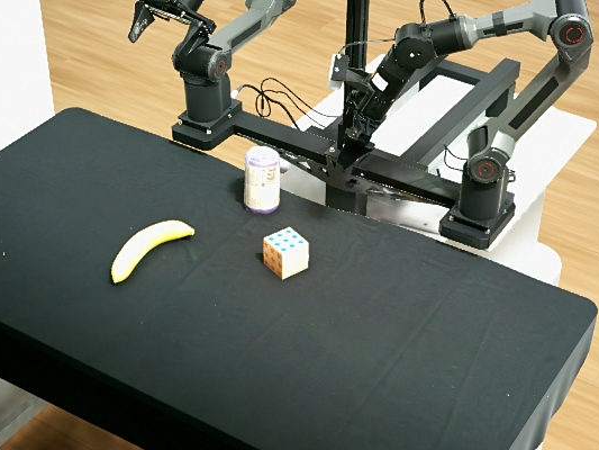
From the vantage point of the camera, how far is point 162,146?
2.365 meters

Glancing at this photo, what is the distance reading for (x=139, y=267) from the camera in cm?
205.6

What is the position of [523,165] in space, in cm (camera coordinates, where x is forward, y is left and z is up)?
(252.7, -48.5, 12.8)

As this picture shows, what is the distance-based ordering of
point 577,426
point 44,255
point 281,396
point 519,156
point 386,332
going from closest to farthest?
point 281,396
point 386,332
point 44,255
point 519,156
point 577,426

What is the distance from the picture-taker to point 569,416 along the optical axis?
279.8 cm

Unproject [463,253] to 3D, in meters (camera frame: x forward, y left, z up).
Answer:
(2.096, -0.295, -0.051)

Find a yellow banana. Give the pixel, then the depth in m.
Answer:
(133, 245), 2.046 m

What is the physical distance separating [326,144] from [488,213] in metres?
0.397

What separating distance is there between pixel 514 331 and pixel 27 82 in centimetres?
110.2

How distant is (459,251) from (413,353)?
0.945 feet

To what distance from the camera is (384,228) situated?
2.152 m

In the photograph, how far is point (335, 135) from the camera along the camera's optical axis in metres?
2.373

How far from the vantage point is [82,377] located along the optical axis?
6.188 ft

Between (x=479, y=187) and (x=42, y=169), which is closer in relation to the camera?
(x=479, y=187)

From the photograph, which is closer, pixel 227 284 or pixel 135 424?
pixel 135 424

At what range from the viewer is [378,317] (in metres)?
1.955

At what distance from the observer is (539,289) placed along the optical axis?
79.42 inches

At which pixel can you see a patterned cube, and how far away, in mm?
(284, 258), 2006 mm

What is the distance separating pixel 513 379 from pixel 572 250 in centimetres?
155.2
